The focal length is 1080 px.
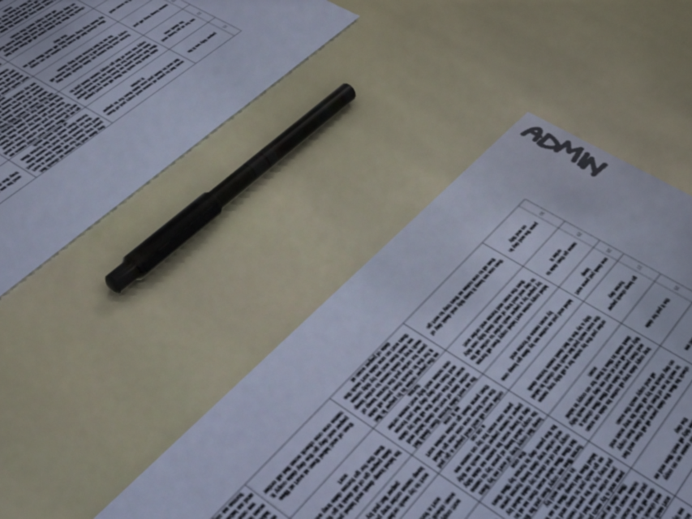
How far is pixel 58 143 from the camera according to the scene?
44.3 cm

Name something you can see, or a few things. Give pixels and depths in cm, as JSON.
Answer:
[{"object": "black pen", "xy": [190, 222], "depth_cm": 40.6}]

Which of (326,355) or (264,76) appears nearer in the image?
(326,355)

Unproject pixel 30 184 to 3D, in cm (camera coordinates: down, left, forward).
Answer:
(-3.0, 12.6, 42.6)

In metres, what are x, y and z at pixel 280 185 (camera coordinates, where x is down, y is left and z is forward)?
(-0.030, 0.027, 0.437)

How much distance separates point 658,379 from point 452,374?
7.3 cm

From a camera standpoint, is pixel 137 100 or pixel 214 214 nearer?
pixel 214 214

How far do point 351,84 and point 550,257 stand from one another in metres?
0.127

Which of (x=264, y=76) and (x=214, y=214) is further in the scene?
(x=264, y=76)

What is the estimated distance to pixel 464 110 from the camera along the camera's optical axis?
47.6 centimetres

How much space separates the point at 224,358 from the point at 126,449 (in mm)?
48

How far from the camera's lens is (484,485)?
34.9 cm

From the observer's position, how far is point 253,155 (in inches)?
17.64

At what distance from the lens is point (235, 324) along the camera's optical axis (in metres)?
0.388

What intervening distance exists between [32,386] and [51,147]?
11.9 centimetres

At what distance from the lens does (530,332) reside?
0.393 metres

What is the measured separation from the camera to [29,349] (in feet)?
1.230

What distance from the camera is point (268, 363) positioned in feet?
1.232
